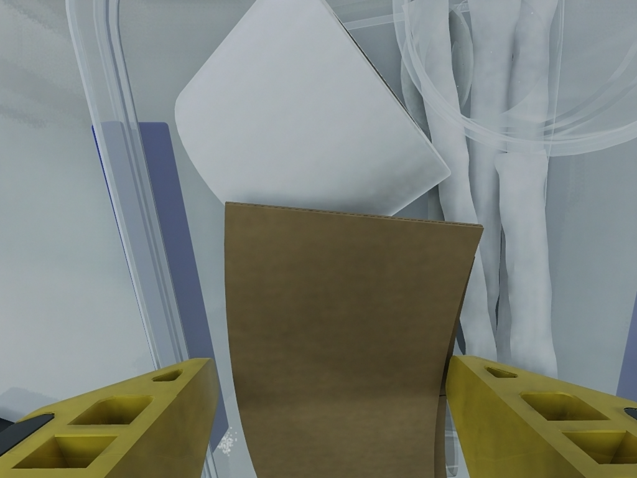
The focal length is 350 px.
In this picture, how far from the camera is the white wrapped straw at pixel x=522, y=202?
Approximately 10.0 cm
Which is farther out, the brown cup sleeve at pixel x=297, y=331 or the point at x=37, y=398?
The point at x=37, y=398
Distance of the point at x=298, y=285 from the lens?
Approximately 8.2 cm
